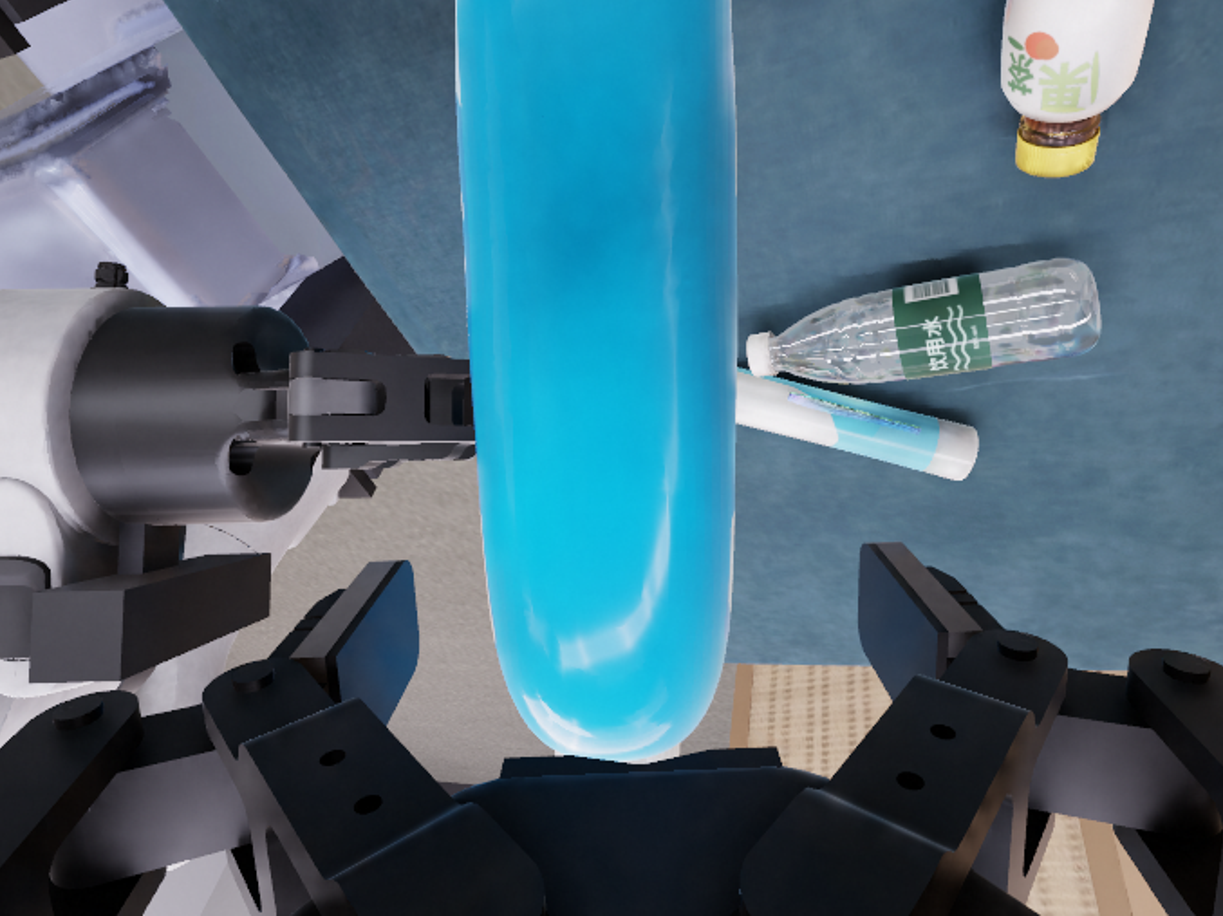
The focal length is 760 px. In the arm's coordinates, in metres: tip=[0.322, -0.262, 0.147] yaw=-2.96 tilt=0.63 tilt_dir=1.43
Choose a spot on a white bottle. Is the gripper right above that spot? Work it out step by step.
White bottle: pixel (1079, 8)
Going straight down, the gripper lands at: (710, 268)
Offset right in the image ≈ 0.141 m
Offset up in the image ≈ 0.009 m
Image right, in the arm's axes = (cos(yaw), sin(yaw)) = (cos(-2.96), sin(-2.96)) = (-0.984, -0.181)
Image up, in the arm's axes = (-sin(yaw), cos(yaw)) = (0.181, -0.984)
Move = offset right * image right + offset up * image up = 0.141 * (-0.984, -0.181) + 0.009 * (0.181, -0.984) = (-0.137, -0.034) m
Target = tip + move = (0.322, -0.262) + (-0.137, -0.034) = (0.185, -0.296) m
Distance to move = sqrt((-0.137)^2 + (-0.034)^2) = 0.141 m
Lined up (within 0.02 m)? 0.141 >= 0.02, so no
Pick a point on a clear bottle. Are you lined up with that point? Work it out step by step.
Clear bottle: pixel (882, 326)
Going straight down, the gripper lands at: (710, 268)
Offset right in the image ≈ 0.093 m
Offset up in the image ≈ -0.196 m
Image right, in the arm's axes = (cos(yaw), sin(yaw)) = (cos(-2.96), sin(-2.96)) = (-0.984, -0.181)
Image up, in the arm's axes = (-sin(yaw), cos(yaw)) = (0.181, -0.984)
Move = offset right * image right + offset up * image up = 0.093 * (-0.984, -0.181) + (-0.196) * (0.181, -0.984) = (-0.127, 0.176) m
Target = tip + move = (0.322, -0.262) + (-0.127, 0.176) = (0.195, -0.086) m
Distance to move = sqrt((-0.127)^2 + 0.176^2) = 0.217 m
Lined up (within 0.02 m)? 0.217 >= 0.02, so no
